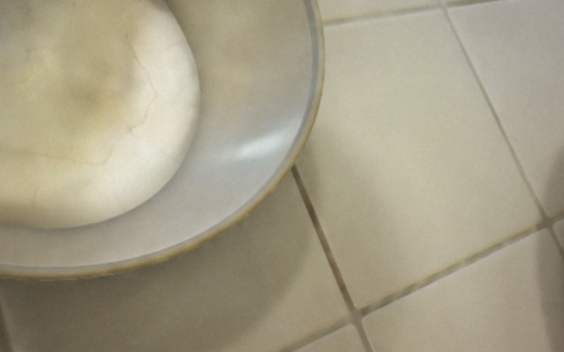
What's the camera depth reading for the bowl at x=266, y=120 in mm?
155 mm.
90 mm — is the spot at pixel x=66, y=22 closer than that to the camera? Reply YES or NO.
NO.
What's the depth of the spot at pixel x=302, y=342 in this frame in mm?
185 mm.
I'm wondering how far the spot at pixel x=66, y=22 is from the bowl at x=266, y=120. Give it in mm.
65 mm.
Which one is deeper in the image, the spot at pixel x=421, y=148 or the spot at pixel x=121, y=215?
The spot at pixel x=421, y=148.
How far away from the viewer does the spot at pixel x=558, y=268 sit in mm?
244 mm.
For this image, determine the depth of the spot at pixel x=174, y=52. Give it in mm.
176 mm.
